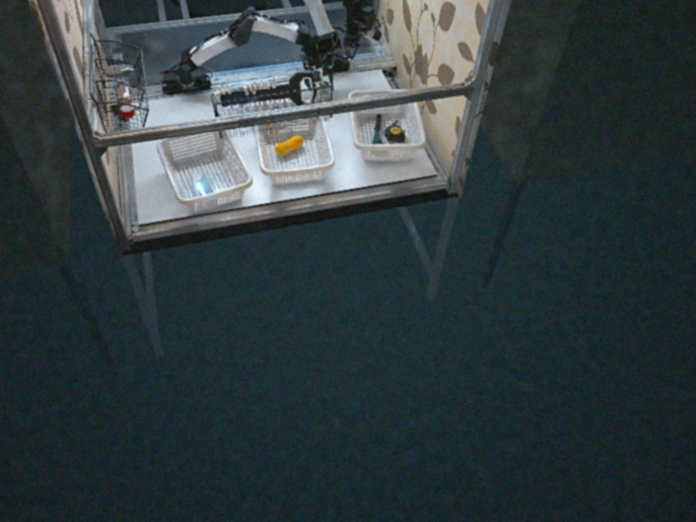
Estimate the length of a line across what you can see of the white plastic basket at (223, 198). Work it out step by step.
Real size ≈ 26.9 cm
Opposite edges: (169, 181), (241, 154)
Apparent size = √((241 - 169)² + (181 - 154)²) = 77 px
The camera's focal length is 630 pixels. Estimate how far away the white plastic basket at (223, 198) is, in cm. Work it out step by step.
Distance from the camera = focal length × real size / apparent size = 630 × 26.9 / 77 = 220.1 cm
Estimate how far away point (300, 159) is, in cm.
237.9
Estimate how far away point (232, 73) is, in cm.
274.6
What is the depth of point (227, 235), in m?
2.235
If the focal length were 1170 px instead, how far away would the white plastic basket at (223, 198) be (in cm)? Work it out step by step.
Distance from the camera = focal length × real size / apparent size = 1170 × 26.9 / 77 = 408.7 cm
